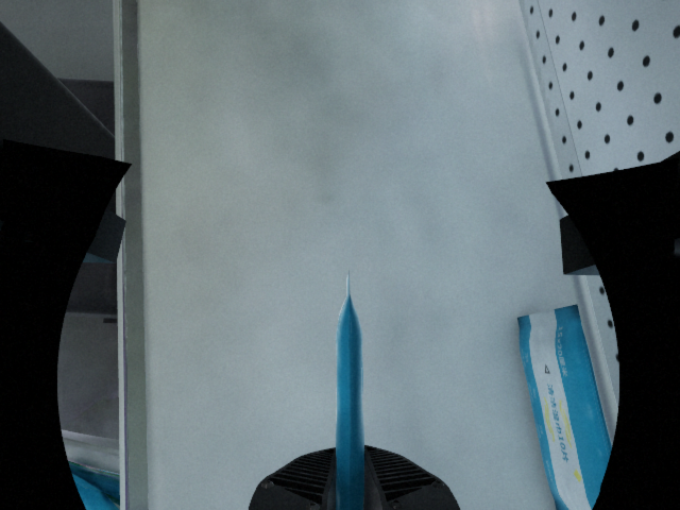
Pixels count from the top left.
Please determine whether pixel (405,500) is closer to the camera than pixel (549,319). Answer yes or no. yes
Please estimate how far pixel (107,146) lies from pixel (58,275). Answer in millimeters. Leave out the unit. 896
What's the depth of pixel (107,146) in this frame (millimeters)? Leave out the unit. 794
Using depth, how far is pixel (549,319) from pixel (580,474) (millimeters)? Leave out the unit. 90
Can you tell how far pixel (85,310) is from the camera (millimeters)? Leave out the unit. 826
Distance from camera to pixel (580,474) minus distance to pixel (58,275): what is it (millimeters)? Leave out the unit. 247
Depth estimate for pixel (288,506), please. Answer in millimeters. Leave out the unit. 131
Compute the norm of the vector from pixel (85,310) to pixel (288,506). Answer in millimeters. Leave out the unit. 829
